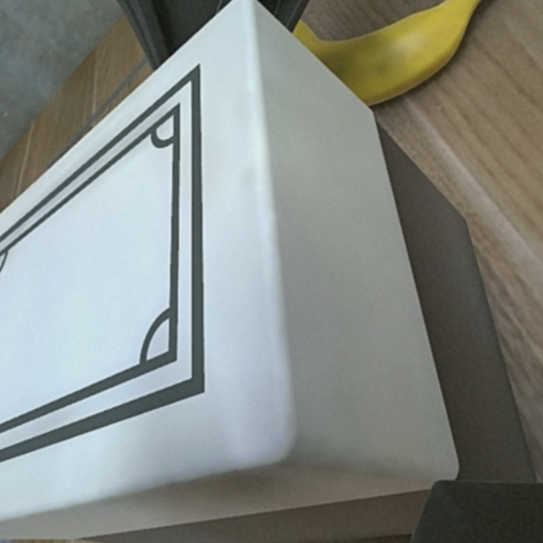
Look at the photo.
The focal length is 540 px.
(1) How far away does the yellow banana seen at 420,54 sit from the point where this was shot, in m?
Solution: About 0.256 m
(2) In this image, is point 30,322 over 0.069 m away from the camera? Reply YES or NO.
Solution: YES
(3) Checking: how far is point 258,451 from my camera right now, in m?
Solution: About 0.084 m
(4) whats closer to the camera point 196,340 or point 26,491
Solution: Point 196,340
